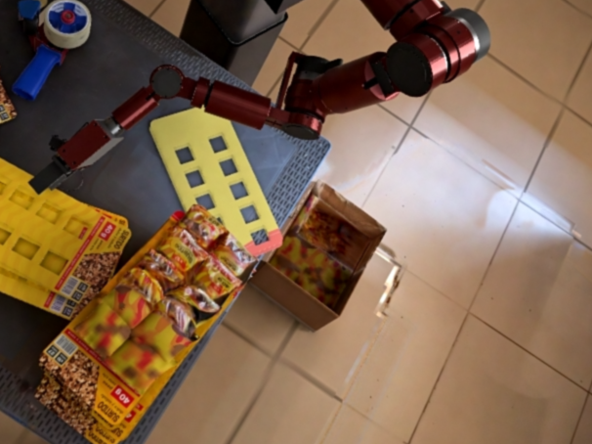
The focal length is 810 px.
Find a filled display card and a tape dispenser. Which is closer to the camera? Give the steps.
Filled display card: pixel (181, 273), depth ≈ 136.9 cm
Tape dispenser: pixel (40, 28), depth ≈ 168.7 cm
Comparison: 136.9 < 168.7
Closer: filled display card
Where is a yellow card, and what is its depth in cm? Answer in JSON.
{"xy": [81, 270], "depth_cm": 143.9}
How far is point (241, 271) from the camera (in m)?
1.409
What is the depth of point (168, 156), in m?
1.662
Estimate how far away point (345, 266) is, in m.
2.335
